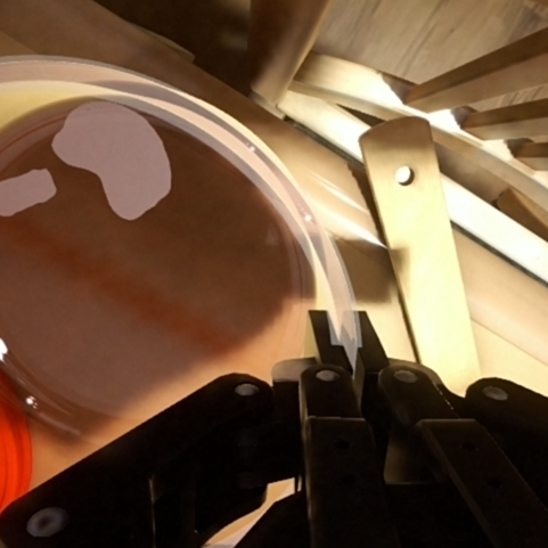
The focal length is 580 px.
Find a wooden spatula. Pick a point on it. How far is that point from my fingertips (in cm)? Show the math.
Where the fingertips would meet: at (330, 340), depth ≈ 17.2 cm
Wooden spatula: at (444, 348), depth ≈ 23.7 cm
Ahead = object depth - fingertip depth = 23.7 - 17.2 = 6.5 cm
Right of the fingertips ≈ 5.4 cm
Down from the fingertips ≈ 1.1 cm
Straight-line distance = sqrt(ahead^2 + right^2 + down^2) = sqrt(6.5^2 + 5.4^2 + 1.1^2) = 8.5 cm
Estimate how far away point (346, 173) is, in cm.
23.5
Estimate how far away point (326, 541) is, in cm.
7.6
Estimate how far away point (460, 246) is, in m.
0.242
